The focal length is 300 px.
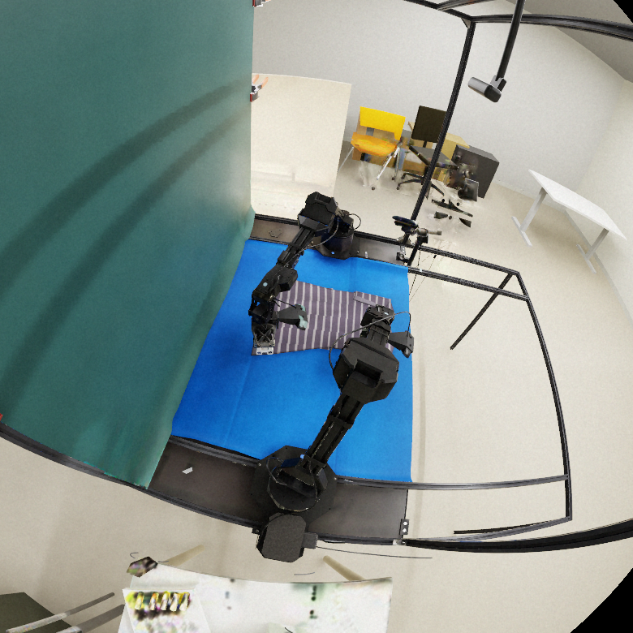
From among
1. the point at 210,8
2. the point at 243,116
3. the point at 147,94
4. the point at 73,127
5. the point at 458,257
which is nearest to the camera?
the point at 73,127

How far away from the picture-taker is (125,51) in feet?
0.878

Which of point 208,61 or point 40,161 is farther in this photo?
point 208,61

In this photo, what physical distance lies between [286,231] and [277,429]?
84.7cm

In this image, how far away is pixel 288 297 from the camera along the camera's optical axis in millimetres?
1063

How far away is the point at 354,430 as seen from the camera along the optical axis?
818 millimetres

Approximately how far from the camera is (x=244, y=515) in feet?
2.086

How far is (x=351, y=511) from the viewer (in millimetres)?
680

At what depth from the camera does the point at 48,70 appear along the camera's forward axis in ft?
0.538

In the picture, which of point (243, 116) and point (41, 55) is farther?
point (243, 116)

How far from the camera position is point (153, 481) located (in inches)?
25.05

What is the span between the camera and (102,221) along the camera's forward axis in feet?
1.249

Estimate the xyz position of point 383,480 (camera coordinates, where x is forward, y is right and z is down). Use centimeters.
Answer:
(72.2, 18.6, 43.5)

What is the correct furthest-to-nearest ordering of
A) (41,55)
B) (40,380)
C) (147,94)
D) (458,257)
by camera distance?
(458,257), (147,94), (40,380), (41,55)

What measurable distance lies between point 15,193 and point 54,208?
73 mm

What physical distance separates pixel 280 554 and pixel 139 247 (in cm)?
71.8

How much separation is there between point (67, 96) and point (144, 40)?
0.199 meters

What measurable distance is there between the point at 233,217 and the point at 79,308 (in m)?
0.790

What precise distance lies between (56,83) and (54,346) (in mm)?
364

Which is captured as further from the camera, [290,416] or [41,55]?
[290,416]

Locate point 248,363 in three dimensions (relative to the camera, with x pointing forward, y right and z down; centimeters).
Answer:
(89.5, -20.2, 14.2)

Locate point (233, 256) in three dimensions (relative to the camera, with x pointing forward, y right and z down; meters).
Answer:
(1.114, -0.316, -0.227)

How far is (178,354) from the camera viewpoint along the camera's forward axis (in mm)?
795
